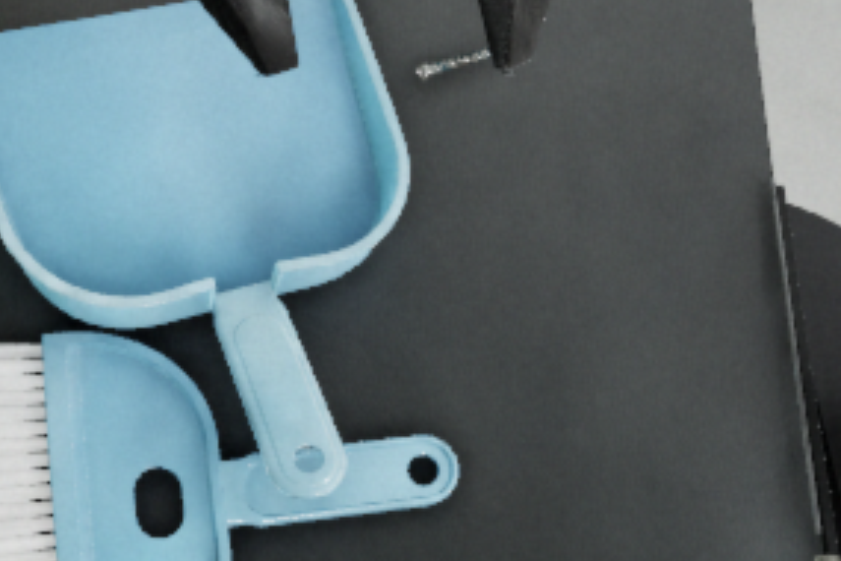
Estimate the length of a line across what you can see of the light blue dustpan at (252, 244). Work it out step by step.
True span ≈ 12.2 cm
Opposite edges: (33, 282), (394, 221)
Apparent span = √((394 − 33)² + (282 − 221)²) = 366 px
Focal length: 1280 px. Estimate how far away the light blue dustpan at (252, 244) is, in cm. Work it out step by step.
Distance from the camera = focal length × true span ÷ apparent span = 1280 × 12.2 ÷ 366 = 42.7 cm
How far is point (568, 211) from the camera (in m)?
0.51
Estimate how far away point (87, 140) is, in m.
0.47
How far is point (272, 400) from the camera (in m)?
0.42
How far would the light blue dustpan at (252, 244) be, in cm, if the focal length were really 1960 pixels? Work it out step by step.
Distance from the camera = focal length × true span ÷ apparent span = 1960 × 12.2 ÷ 366 = 65.3 cm
